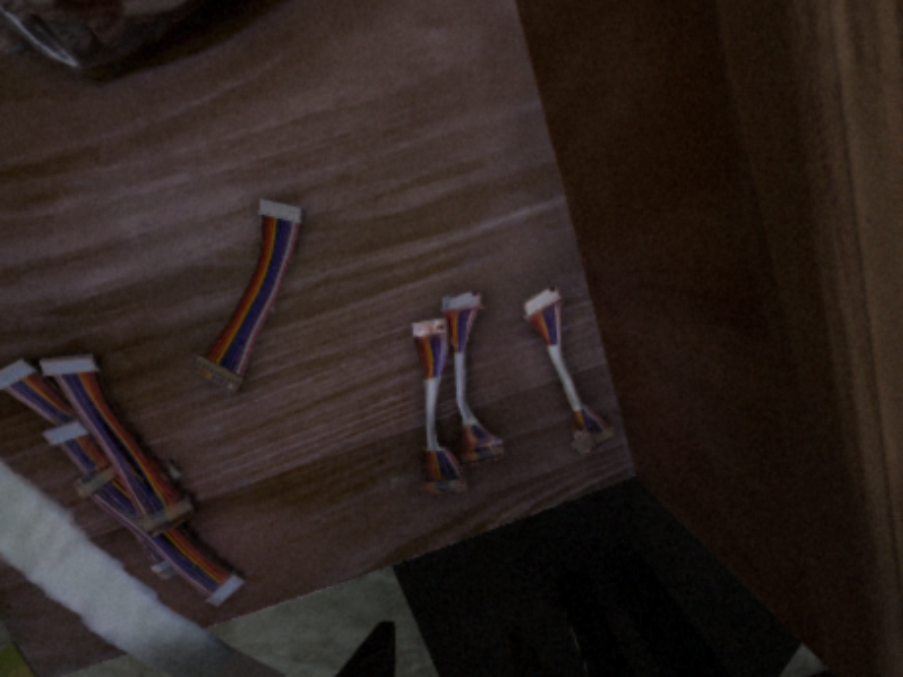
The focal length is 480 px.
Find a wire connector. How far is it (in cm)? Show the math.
Position in the image: (437, 335)
Opposite edges: (422, 321), (444, 493)
Size in pixels = √((444 - 422)² + (493 - 321)²) = 173 px
Real size ≈ 10.4 cm
Distance from the camera = focal length × real size / size in pixels = 480 × 10.4 / 173 = 28.9 cm
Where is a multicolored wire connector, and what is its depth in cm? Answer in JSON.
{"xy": [219, 581], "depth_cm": 29.9}
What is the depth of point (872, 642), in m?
0.13
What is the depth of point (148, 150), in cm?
24.9
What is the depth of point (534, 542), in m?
0.76
